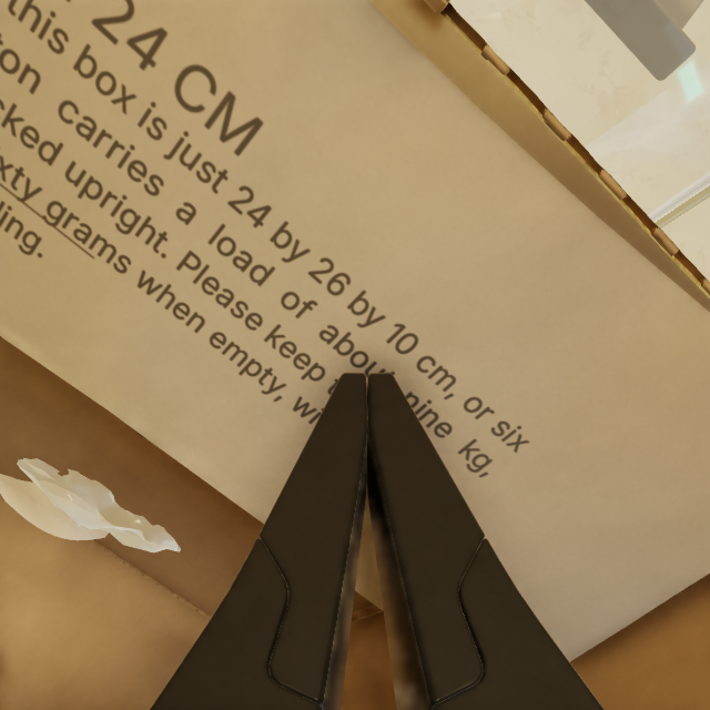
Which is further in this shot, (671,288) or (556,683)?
(671,288)

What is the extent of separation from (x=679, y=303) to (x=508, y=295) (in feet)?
0.091

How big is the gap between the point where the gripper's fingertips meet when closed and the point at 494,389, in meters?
0.024

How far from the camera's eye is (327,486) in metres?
0.071

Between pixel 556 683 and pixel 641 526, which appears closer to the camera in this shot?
pixel 556 683

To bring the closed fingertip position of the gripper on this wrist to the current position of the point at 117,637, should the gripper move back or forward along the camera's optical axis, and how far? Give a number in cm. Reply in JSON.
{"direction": "forward", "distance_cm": 13.2}

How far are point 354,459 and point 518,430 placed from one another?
42mm

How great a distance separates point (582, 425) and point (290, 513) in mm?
60

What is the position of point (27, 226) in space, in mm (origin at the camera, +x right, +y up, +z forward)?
(-57, 22, 95)

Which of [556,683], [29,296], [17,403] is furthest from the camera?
[17,403]

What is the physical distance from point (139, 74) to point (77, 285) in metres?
0.038

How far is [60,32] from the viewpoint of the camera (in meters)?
0.082

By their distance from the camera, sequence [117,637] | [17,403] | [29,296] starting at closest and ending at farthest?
[29,296], [17,403], [117,637]

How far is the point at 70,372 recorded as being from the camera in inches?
4.21

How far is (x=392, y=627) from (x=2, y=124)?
0.097m

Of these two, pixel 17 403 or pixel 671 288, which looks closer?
pixel 671 288

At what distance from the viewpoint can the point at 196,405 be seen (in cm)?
10.8

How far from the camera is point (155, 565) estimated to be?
22.3cm

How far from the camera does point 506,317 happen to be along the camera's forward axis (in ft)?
0.309

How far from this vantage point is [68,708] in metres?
0.223

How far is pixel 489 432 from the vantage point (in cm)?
10.3

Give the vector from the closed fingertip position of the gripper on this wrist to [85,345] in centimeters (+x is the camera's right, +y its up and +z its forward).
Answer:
(-5.3, 0.8, 0.8)

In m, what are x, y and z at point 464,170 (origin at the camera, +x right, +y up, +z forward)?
(0.017, 0.029, 0.086)

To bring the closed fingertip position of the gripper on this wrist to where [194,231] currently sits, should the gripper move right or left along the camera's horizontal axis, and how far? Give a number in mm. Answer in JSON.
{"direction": "left", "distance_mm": 29}

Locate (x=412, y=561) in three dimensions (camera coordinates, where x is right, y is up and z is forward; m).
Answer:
(0.006, -0.023, 0.062)

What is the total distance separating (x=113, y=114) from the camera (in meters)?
0.086

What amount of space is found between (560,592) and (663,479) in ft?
0.110
